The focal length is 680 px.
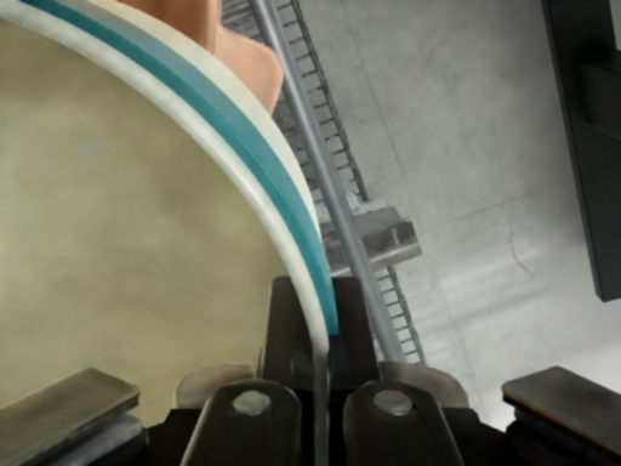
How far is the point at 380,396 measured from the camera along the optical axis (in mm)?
82

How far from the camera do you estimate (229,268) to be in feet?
0.512

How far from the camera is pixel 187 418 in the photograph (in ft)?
0.288

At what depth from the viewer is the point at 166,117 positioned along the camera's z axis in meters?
0.144

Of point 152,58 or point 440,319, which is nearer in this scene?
point 152,58

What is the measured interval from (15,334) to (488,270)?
952 mm

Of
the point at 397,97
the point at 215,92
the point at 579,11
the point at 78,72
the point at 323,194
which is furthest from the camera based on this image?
the point at 397,97

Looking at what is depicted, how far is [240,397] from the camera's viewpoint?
0.082 m

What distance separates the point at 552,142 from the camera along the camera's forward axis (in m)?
0.981

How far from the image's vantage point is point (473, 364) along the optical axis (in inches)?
43.65

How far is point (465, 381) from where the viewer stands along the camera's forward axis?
1120 mm

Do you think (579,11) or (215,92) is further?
(579,11)

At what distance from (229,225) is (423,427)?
0.085m

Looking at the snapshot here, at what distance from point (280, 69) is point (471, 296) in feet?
3.099

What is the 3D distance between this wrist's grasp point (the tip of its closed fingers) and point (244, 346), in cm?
4.1

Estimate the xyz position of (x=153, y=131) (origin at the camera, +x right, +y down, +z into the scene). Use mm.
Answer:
(-34, -22, 145)

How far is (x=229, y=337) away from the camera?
0.162 m

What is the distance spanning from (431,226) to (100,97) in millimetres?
908

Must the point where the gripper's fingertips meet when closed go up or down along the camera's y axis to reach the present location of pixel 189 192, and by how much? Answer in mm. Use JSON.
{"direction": "up", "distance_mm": 26}

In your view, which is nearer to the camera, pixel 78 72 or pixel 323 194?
pixel 78 72

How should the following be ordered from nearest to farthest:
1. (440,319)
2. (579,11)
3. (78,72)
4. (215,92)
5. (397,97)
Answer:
(215,92), (78,72), (579,11), (397,97), (440,319)

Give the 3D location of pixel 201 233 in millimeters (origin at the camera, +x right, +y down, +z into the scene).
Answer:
(-24, 0, 153)

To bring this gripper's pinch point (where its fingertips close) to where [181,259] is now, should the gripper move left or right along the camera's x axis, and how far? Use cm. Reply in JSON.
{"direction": "left", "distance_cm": 3.1}

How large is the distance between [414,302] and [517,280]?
0.163 meters

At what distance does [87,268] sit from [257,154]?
0.079m

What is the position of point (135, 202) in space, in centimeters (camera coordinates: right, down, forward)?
(-3.9, -0.7, 15.1)

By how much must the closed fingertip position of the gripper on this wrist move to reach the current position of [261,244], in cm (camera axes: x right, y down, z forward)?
(-1.3, -1.5, 2.7)
